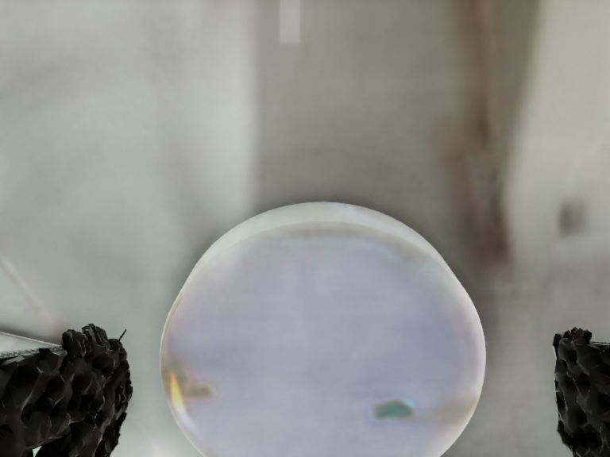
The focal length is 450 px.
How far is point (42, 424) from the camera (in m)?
0.062
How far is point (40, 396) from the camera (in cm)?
6.4
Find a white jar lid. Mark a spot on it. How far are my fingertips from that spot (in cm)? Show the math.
Where the fingertips would meet: pixel (337, 371), depth ≈ 9.0 cm
White jar lid: pixel (290, 299), depth ≈ 8.6 cm
Ahead = object depth - fingertip depth = 8.6 - 9.0 = -0.4 cm
Right of the fingertips ≈ -0.9 cm
Down from the fingertips ≈ -1.5 cm
Straight-line distance = √(ahead² + right² + down²) = √((-0.4)² + (-0.9)² + (-1.5)²) = 1.8 cm
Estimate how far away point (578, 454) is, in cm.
7.9
